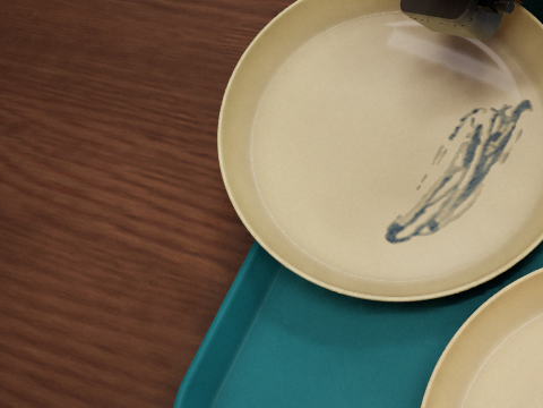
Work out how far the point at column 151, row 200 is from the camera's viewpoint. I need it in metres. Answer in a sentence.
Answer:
I'd say 0.44 metres.
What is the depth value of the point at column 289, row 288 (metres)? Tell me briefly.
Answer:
Estimated at 0.39 metres.
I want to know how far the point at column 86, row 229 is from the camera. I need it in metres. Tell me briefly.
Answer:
Approximately 0.45 metres.
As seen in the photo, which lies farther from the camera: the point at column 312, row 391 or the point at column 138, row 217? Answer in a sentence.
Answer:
It would be the point at column 138, row 217.
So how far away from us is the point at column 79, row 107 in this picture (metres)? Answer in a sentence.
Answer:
The depth is 0.49 metres.
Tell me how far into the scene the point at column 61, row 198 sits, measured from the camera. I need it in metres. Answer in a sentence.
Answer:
It's about 0.46 metres away.
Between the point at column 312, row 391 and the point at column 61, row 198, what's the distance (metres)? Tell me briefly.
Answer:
Close to 0.20 metres.
